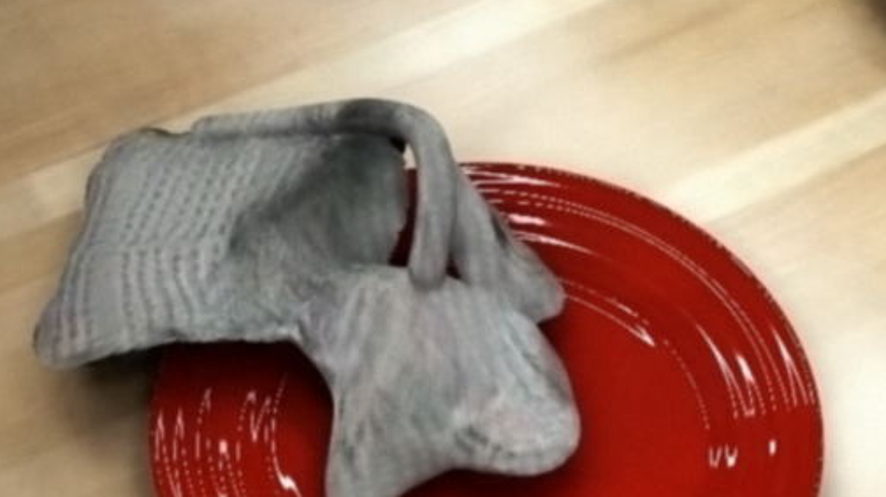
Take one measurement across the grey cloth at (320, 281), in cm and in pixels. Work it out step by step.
Real size ~ 23.0 cm
Edges: (94, 165), (580, 416)
Size in the image = sqrt((580 - 94)**2 + (416 - 165)**2) = 547 px
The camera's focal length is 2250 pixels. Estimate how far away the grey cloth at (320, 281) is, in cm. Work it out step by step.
Depth = focal length * real size / size in the image = 2250 * 23.0 / 547 = 94.6 cm
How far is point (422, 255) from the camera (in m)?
0.88
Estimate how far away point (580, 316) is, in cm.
93.3
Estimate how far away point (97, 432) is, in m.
0.89
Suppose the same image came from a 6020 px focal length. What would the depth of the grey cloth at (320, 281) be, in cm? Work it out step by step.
Depth = focal length * real size / size in the image = 6020 * 23.0 / 547 = 253.1 cm
